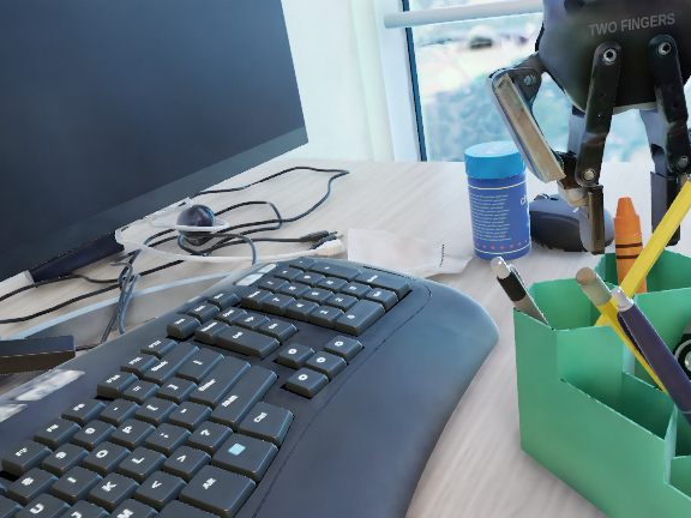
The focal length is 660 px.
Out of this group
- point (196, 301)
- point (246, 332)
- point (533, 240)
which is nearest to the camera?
point (246, 332)

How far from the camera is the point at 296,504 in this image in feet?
0.982

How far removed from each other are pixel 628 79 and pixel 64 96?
1.217 feet

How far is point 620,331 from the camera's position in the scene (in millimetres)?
256

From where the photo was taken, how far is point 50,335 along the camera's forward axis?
543mm

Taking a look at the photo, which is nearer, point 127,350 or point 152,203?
point 127,350

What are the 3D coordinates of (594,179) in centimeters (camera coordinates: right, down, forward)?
(12.4, -4.0, 32.1)

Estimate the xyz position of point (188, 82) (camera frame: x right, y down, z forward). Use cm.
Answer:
(-13.1, -14.9, 56.0)

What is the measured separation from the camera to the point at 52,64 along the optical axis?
0.462 m

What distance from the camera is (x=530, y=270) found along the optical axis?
0.548 meters

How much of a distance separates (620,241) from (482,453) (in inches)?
5.36

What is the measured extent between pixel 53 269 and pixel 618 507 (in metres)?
0.609

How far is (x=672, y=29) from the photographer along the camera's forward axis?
299 millimetres

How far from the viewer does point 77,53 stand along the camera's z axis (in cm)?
47.7

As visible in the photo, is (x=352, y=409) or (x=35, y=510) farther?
(x=352, y=409)

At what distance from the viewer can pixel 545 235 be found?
0.577 meters

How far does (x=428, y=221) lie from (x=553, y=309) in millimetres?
364

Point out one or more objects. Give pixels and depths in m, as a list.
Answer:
- blue gum bottle (499, 199): 0.551 m
- dark purple pen (647, 344): 0.244 m
